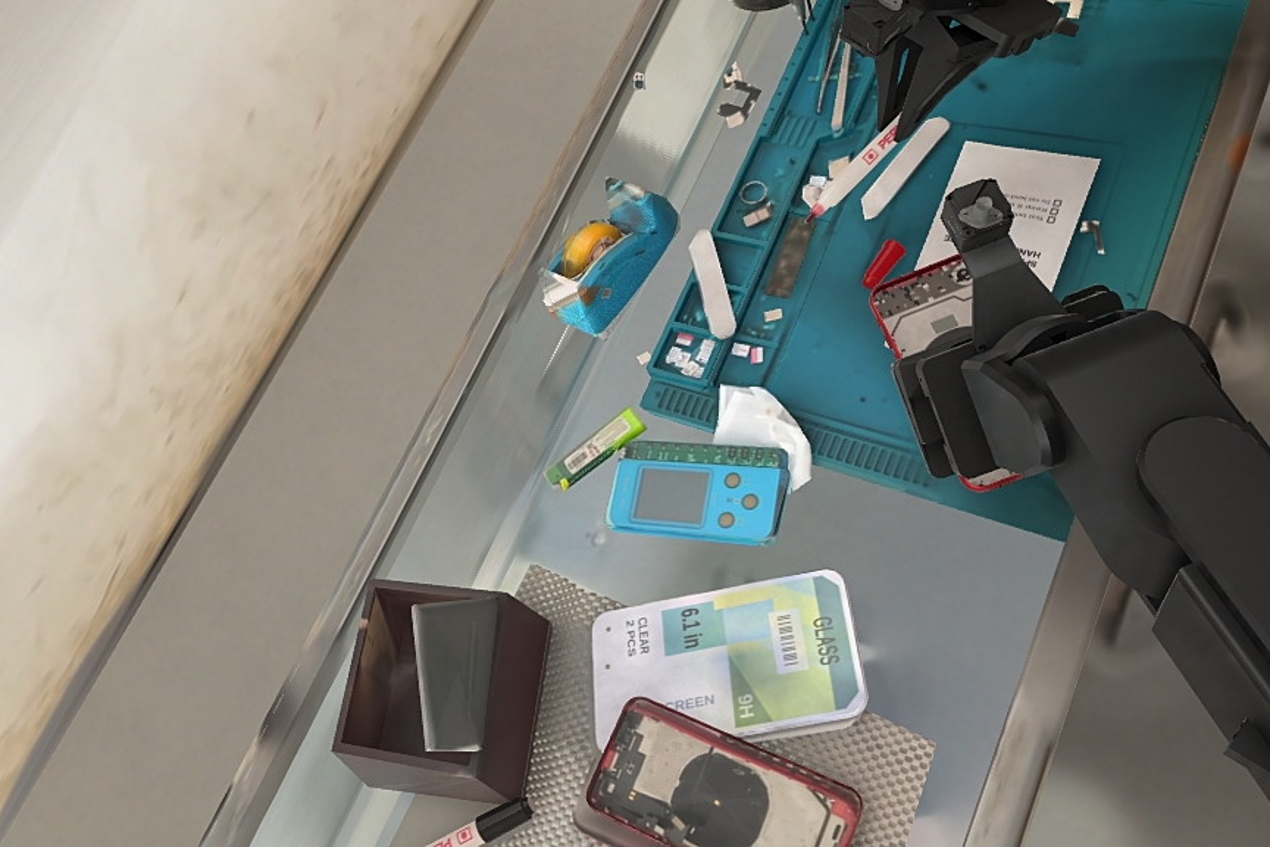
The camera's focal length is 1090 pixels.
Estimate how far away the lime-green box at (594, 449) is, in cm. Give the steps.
Actual size ≈ 8.0 cm
Opposite edges: (549, 483), (639, 416)
Size in the image = √((639 - 549)² + (483 - 416)²) = 112 px
Distance = focal length × actual size / size in the image = 1090 × 8.0 / 112 = 77.9 cm
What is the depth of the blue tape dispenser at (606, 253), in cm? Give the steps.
Actual size ≈ 11.7 cm
Opposite edges: (561, 322), (648, 191)
Size in the image = √((648 - 561)² + (322 - 191)²) = 157 px
Distance = focal length × actual size / size in the image = 1090 × 11.7 / 157 = 81.2 cm
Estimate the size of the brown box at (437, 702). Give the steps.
Actual size ≈ 13.6 cm
Opposite edges: (423, 794), (456, 586)
Size in the image = √((456 - 423)² + (794 - 586)²) = 211 px
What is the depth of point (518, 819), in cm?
68.5
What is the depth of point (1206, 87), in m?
0.75
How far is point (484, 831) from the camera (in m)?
0.69
